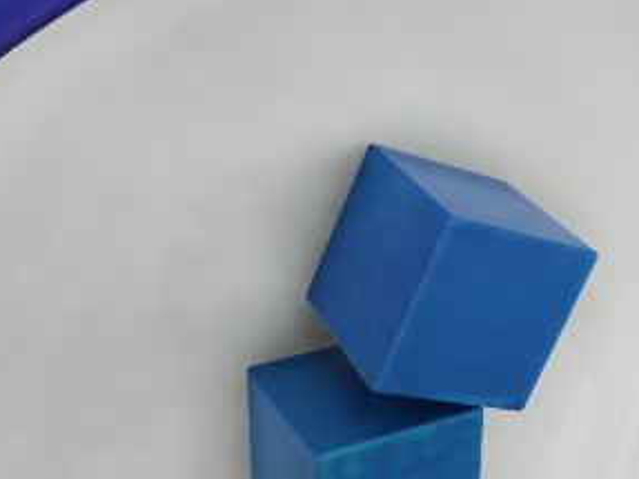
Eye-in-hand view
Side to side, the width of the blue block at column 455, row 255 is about 3 centimeters.
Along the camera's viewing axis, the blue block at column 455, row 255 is 10 centimeters out.
